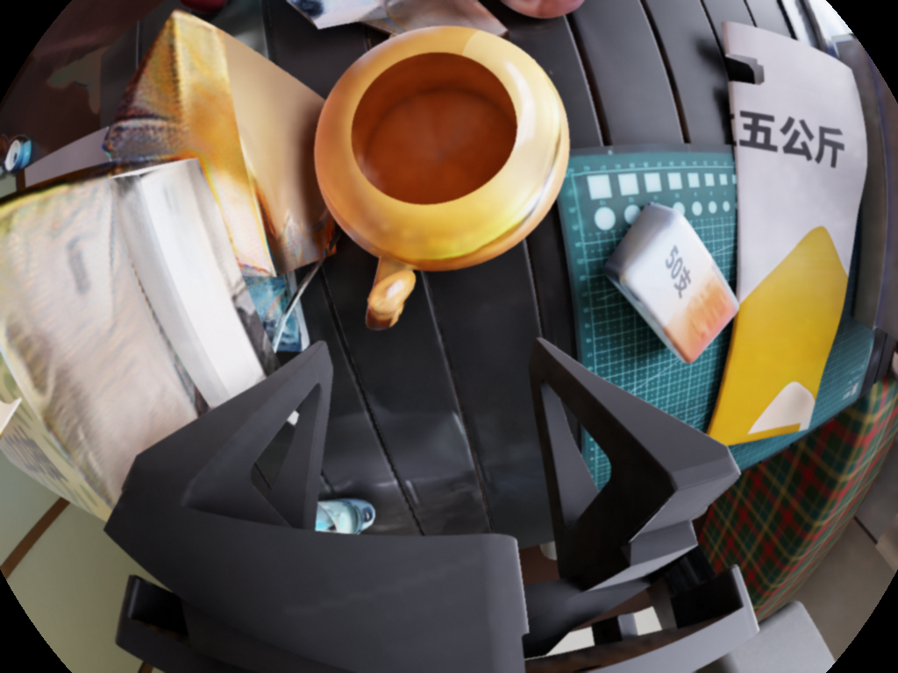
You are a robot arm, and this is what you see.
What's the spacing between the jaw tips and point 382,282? 3.1 centimetres
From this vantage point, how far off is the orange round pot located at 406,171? 16.4 centimetres
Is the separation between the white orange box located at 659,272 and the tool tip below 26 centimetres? Yes
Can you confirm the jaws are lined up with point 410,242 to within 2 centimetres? No
